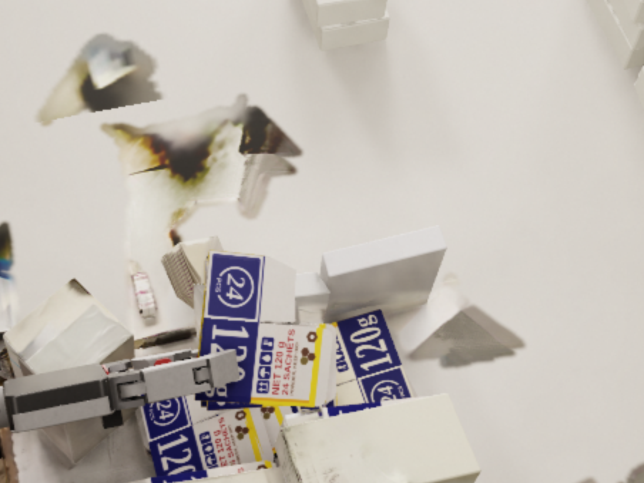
- sensor-to-white rectangular block at <392, 450> distance: 1.70 m.
- the spot at pixel <164, 458> depth: 1.89 m.
- the spot at pixel <529, 93> depth value: 2.31 m.
- the spot at pixel <428, 362> depth from viewpoint: 2.04 m.
- the spot at pixel <516, 110> camera depth: 2.29 m.
